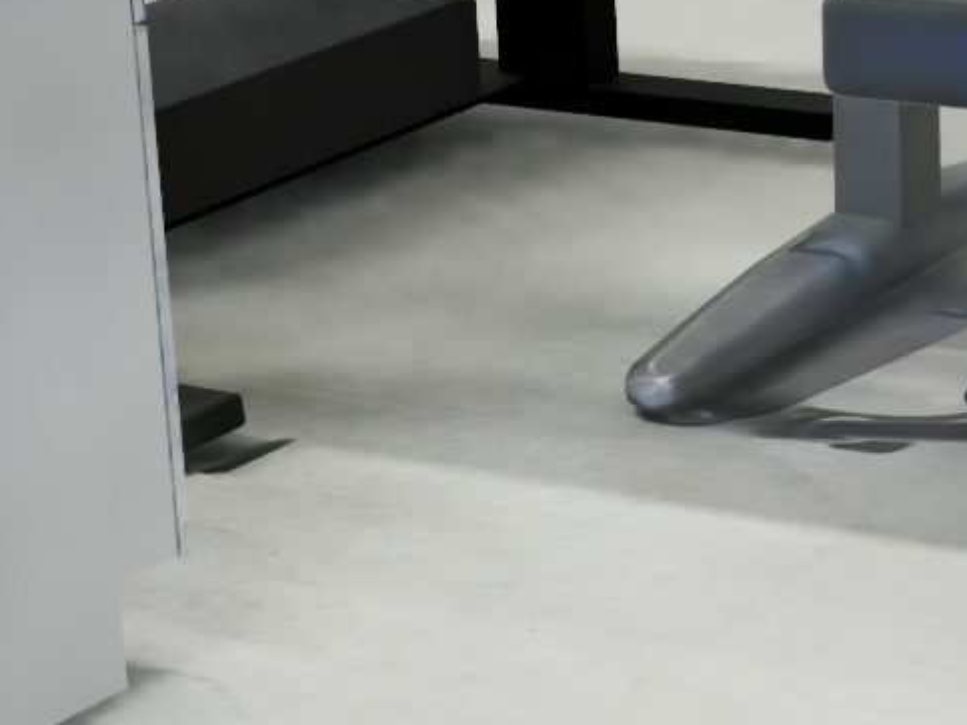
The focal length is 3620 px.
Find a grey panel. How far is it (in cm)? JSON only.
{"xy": [169, 407], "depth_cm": 198.7}
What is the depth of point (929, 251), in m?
2.67
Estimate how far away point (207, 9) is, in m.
3.08
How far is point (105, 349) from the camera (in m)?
1.94
